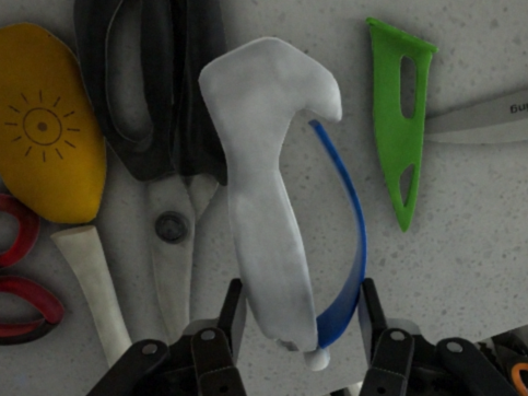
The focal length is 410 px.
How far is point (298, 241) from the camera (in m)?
0.171
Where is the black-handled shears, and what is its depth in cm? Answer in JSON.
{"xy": [169, 27], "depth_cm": 18.7}
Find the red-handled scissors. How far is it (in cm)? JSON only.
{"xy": [49, 323], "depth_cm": 23.8}
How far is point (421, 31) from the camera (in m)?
0.198
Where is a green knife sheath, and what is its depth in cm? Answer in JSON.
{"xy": [400, 134], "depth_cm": 20.4}
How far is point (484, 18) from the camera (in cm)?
19.6
